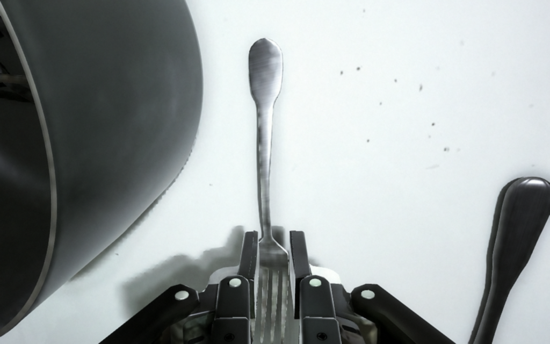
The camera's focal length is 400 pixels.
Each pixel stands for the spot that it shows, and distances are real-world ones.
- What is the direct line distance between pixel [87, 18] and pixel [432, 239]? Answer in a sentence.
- The distance separating pixel [87, 18] and pixel [432, 239] is roughly 19.0 centimeters.
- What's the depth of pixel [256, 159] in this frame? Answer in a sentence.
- Pixel [256, 159] has a depth from the camera of 22.1 centimeters.
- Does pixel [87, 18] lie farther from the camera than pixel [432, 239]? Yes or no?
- No.
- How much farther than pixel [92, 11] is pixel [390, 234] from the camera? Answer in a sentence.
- Behind pixel [92, 11], at a greater camera distance, sits pixel [390, 234], by 10.3 centimeters.
